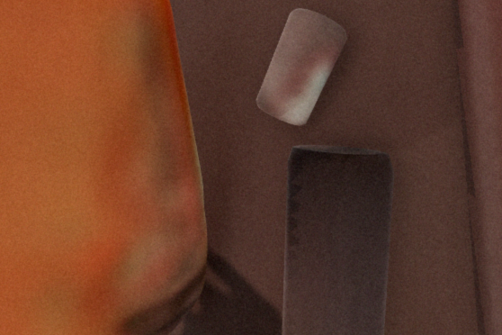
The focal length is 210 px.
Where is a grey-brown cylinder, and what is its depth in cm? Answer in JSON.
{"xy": [340, 257], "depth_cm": 5.8}
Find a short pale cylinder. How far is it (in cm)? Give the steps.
Pixel: (309, 72)
Endpoints: (275, 116), (323, 15)
Size in the image = sqrt((323 - 275)**2 + (116 - 15)**2) = 112 px
Actual size ~ 3.8 cm
Distance = focal length * actual size / size in the image = 210 * 3.8 / 112 = 7.1 cm
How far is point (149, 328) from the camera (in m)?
0.102
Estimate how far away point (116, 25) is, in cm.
6.4
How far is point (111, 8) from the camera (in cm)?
6.3
